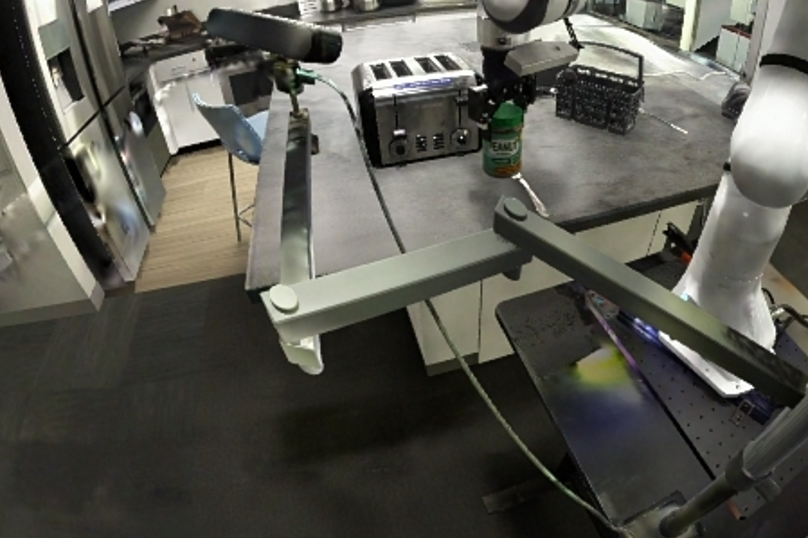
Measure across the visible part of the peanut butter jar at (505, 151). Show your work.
Actual size ~ 7.1 cm
Endpoints: (482, 151), (521, 151)
Size in the image = 521 - 482 = 39 px
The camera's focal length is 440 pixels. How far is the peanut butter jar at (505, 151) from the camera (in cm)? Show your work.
Distance from the camera = focal length * actual size / size in the image = 440 * 7.1 / 39 = 80.1 cm
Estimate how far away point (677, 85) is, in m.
1.424
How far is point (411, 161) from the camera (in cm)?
98.2
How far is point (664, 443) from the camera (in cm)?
48.8
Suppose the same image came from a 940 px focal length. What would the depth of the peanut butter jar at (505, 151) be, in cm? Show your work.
Distance from the camera = focal length * actual size / size in the image = 940 * 7.1 / 39 = 171.1 cm
